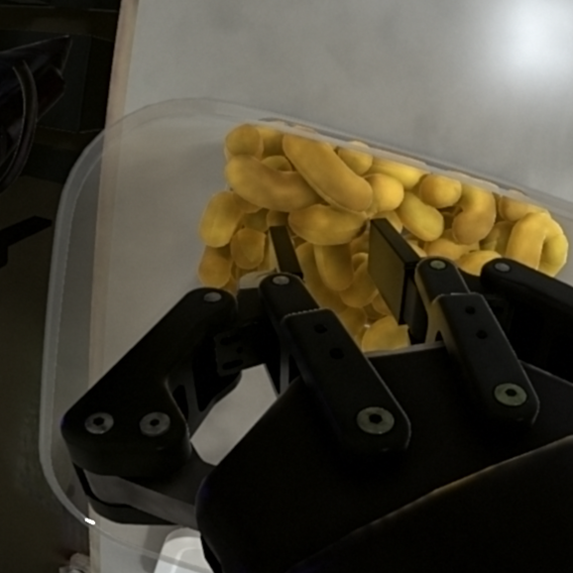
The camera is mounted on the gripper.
(1) Figure out whether the puff at (x=341, y=229) or the surface at (x=437, y=98) is nearer the camera.
Solution: The puff at (x=341, y=229) is in front.
(2) how far apart the puff at (x=341, y=229) and the surface at (x=489, y=285)
Measure in centimetres.
Solution: Somewhere around 5.9 cm.
(3) camera to the surface at (x=1, y=511) distance pls
Measure in centimetres.
Solution: 150.4 cm or so.
(4) depth from camera for the surface at (x=98, y=555)
Measure in centimetres.
Solution: It's 33.8 cm away.
(5) how far away is the surface at (x=94, y=403) from the camera in this shot
Measure in centimetres.
Solution: Close to 8.3 cm.
